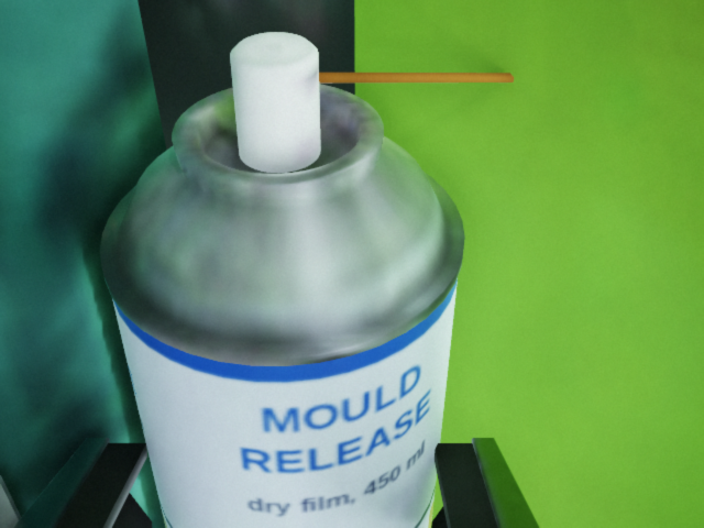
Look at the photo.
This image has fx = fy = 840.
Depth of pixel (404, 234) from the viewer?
around 127 mm
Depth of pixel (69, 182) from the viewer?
around 141 mm
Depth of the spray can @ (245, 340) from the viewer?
around 121 mm
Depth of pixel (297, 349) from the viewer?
around 120 mm
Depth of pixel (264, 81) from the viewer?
around 119 mm
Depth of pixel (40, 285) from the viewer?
around 144 mm
